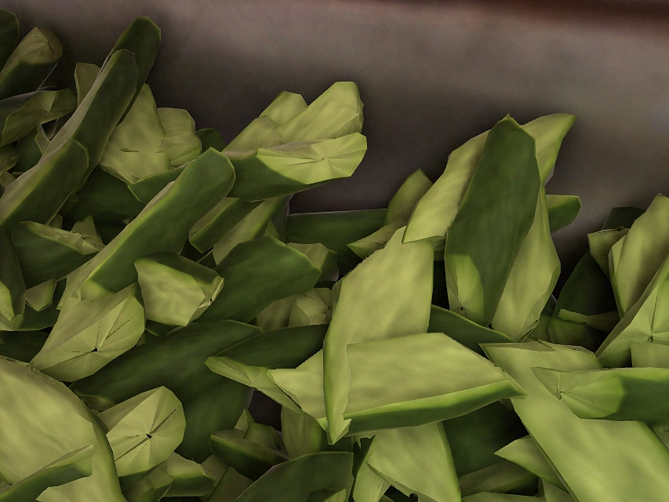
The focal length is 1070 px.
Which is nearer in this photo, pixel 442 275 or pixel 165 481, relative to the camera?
pixel 165 481

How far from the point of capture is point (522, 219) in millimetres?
227

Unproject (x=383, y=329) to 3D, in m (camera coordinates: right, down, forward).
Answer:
(0.010, 0.016, 0.214)

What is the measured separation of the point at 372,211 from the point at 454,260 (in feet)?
0.18

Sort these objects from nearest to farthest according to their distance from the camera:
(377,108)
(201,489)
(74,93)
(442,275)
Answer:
(201,489) < (442,275) < (377,108) < (74,93)

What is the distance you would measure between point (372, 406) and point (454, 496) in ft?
0.09

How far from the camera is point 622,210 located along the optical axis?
0.25m

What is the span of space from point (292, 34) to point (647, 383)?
147 mm

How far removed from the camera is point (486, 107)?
0.865 feet

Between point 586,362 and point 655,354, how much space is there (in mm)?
17

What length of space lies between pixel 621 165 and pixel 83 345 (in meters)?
0.13

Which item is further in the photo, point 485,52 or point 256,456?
point 485,52

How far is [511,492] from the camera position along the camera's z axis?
0.22 m

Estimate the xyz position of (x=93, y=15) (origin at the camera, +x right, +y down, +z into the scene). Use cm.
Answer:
(-7.3, -7.2, 32.4)

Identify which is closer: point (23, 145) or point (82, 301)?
point (82, 301)

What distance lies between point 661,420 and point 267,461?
0.09m

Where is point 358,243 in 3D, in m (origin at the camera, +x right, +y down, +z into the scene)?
(0.006, -0.002, 0.255)

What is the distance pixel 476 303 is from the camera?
22.2cm

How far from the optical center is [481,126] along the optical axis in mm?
267

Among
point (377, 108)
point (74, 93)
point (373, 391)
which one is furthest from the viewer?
point (74, 93)

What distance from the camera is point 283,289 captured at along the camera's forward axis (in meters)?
0.24

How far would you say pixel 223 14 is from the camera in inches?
11.68

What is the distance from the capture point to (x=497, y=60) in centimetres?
25.6
